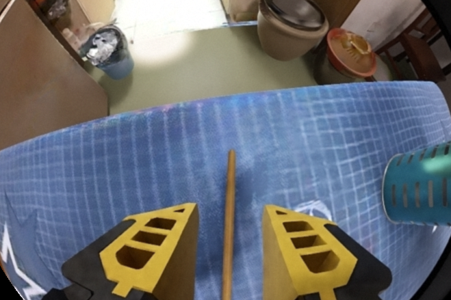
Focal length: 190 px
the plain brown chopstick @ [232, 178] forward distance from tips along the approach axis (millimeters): 34
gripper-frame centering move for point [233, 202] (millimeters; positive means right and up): (1, -17)
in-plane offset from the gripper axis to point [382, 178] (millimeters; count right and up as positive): (145, -22)
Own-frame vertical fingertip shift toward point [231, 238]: down
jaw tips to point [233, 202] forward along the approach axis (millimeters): 24
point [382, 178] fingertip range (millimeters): 153
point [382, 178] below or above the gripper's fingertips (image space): above
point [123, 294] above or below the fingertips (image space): below
